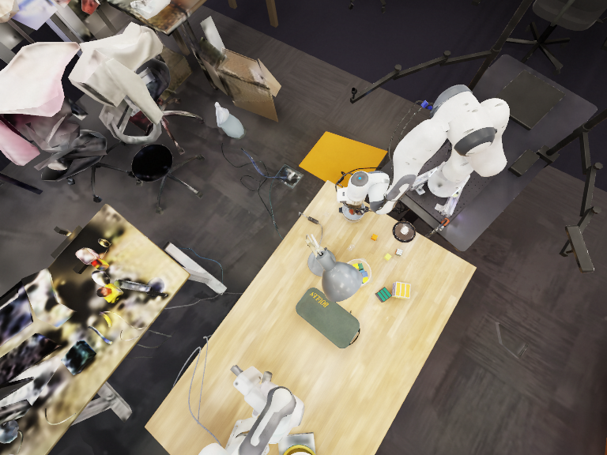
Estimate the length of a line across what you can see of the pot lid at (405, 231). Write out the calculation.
True size ≈ 12.2 cm
Opposite edges: (392, 231), (415, 231)
Apparent size = 415 - 392 = 23 px
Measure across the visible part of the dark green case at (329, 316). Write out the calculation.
True size ≈ 15.5 cm
Opposite edges: (318, 330), (339, 305)
Apparent size = sqrt((339 - 318)^2 + (330 - 305)^2) = 33 px
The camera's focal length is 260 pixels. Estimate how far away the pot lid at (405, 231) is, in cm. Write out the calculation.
Distance from the camera = focal length * true size / apparent size = 260 * 12.2 / 23 = 137.9 cm
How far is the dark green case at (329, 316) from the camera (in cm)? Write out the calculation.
Distance from the camera = focal length * true size / apparent size = 260 * 15.5 / 33 = 122.1 cm
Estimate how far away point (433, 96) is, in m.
2.536
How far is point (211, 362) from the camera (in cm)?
130.2
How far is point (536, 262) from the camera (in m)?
2.009
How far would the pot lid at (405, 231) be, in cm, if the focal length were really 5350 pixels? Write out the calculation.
Distance from the camera = focal length * true size / apparent size = 5350 * 12.2 / 23 = 2837.8 cm
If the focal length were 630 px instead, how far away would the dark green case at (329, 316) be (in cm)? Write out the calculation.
Distance from the camera = focal length * true size / apparent size = 630 * 15.5 / 33 = 295.9 cm
